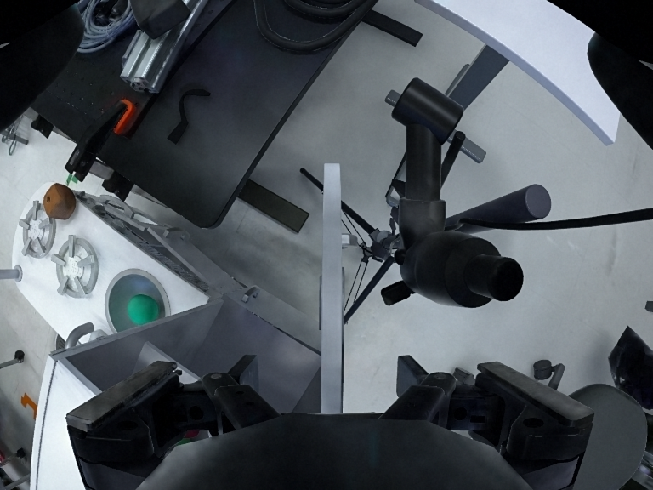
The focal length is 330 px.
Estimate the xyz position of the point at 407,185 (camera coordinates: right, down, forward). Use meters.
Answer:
(0.051, -0.037, 0.196)

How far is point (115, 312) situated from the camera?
0.578 m

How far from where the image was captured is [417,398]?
0.086 meters

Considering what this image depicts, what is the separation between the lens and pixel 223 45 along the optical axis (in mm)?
328

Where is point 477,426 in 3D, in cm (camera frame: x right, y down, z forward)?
(5.8, 6.9, 10.2)

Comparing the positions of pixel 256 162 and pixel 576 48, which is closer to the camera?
pixel 256 162

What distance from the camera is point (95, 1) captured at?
0.970 ft

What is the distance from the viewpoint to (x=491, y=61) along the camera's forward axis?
22.54 inches

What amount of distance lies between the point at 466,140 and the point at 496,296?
3.462 feet

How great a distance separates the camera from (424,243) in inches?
6.81

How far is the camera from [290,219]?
0.984 meters

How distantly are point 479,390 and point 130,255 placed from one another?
2.120ft

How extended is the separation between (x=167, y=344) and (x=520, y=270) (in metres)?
0.466

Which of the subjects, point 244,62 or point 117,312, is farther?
point 117,312

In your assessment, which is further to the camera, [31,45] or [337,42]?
[337,42]

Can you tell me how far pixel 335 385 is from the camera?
0.133m

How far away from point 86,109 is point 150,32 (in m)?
0.146
